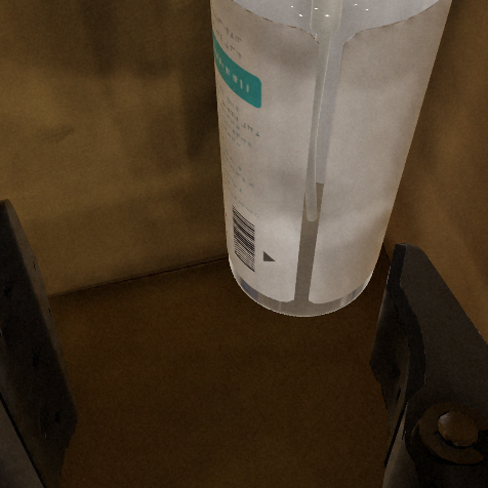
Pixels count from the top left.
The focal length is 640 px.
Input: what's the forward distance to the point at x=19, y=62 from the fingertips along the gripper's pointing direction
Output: 2.9 cm
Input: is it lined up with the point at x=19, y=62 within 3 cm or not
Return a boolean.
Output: False
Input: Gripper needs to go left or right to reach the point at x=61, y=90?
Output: Left
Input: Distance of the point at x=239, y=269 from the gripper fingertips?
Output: 3.1 cm
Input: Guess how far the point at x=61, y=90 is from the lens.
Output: 13.9 cm
